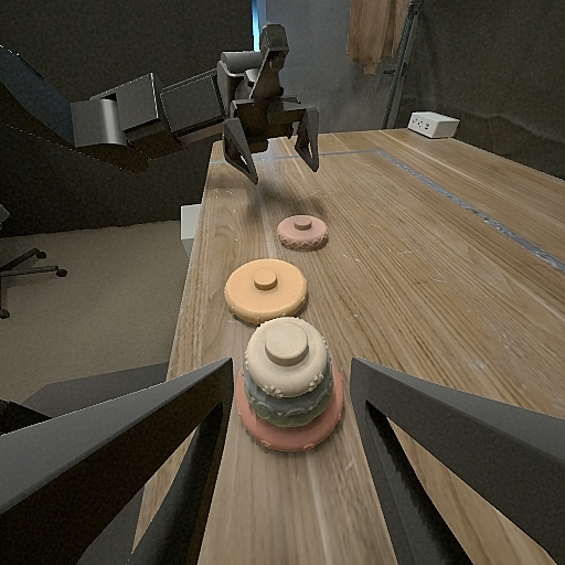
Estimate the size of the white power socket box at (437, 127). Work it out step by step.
Real span ≈ 14.6 cm
Endpoints: (410, 119), (454, 132)
Span in the image = √((454 - 410)² + (132 - 119)²) = 46 px
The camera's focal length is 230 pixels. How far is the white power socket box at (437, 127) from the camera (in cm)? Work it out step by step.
Depth = focal length × real span / span in the image = 230 × 14.6 / 46 = 73.0 cm
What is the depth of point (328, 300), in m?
0.261
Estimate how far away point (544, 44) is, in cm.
46.3
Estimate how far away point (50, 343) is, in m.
1.229
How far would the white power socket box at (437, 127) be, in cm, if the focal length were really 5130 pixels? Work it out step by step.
Depth = focal length × real span / span in the image = 5130 × 14.6 / 46 = 1628.2 cm
